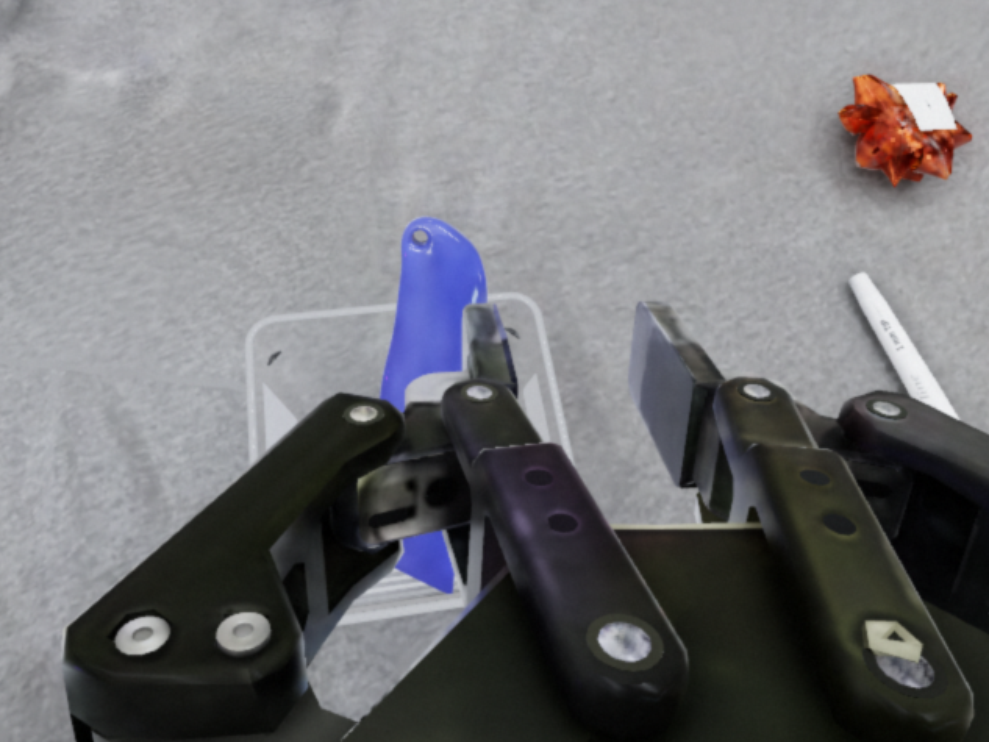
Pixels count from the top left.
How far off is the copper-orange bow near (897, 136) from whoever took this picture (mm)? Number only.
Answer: 369
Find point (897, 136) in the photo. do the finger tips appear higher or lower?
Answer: lower
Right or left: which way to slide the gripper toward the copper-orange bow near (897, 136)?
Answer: right
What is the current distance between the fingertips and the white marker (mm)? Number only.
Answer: 255
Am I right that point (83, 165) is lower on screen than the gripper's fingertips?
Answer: no
